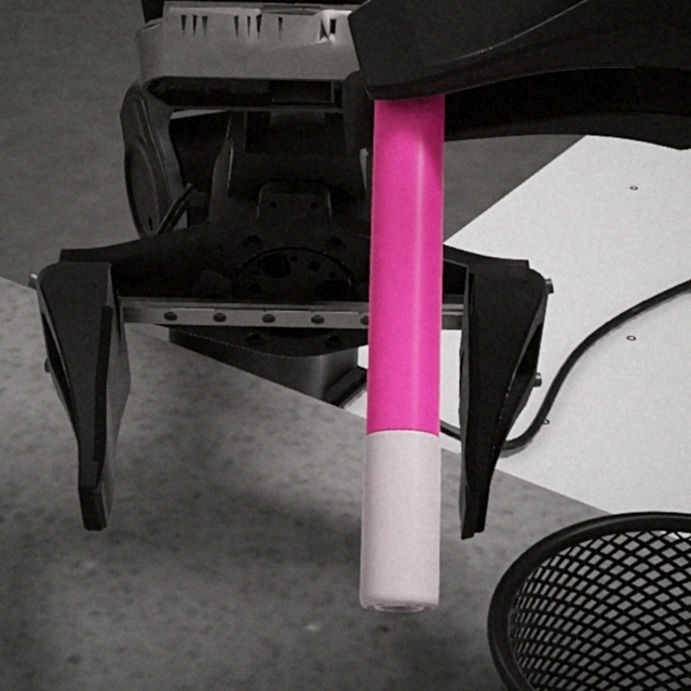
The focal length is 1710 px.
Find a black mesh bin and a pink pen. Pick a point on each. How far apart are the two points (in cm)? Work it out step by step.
Black mesh bin: pixel (507, 603), depth ~ 40.3 cm
Pink pen: pixel (402, 202), depth ~ 36.8 cm
Gap in the image plane ~ 9.5 cm
Depth gap = 40.3 - 36.8 = 3.5 cm
Distance = sqrt(gap in the image plane**2 + depth gap**2) = sqrt(9.5**2 + 3.5**2) = 10.1 cm
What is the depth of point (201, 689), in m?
0.518
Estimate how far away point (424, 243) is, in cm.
36.6
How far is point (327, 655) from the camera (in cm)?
53.1
